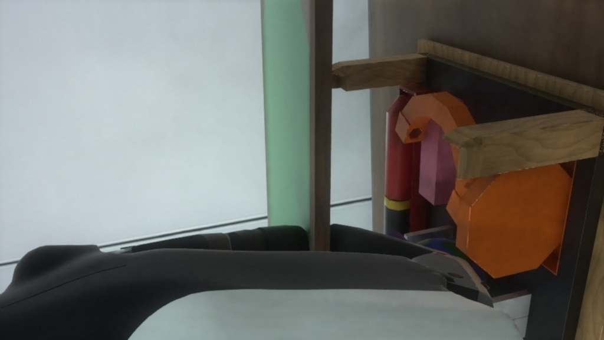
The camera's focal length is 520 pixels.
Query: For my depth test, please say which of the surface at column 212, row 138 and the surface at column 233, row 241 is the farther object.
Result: the surface at column 212, row 138
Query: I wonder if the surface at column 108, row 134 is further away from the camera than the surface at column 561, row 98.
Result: yes
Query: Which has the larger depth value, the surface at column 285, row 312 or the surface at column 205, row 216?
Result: the surface at column 205, row 216
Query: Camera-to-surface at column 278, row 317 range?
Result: 3.5 inches
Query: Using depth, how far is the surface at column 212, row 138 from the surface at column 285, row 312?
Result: 15.5 inches
